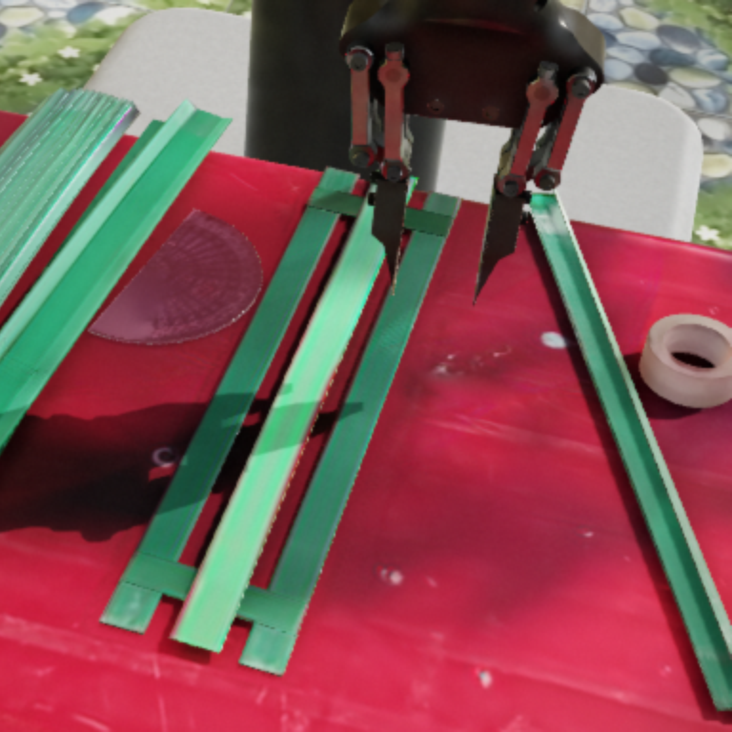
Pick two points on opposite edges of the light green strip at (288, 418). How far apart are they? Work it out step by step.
True size ≈ 2.0 cm
Endpoints: (268, 410), (312, 429)
Size in the image = √((312 - 268)² + (429 - 410)²) = 48 px
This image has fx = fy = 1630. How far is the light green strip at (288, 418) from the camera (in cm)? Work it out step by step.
Depth = focal length · true size / size in the image = 1630 · 2.0 / 48 = 67.9 cm
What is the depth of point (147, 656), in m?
0.573
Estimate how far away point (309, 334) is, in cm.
69.7
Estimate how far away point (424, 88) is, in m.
0.582
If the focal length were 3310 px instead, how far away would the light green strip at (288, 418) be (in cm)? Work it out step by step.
Depth = focal length · true size / size in the image = 3310 · 2.0 / 48 = 137.9 cm
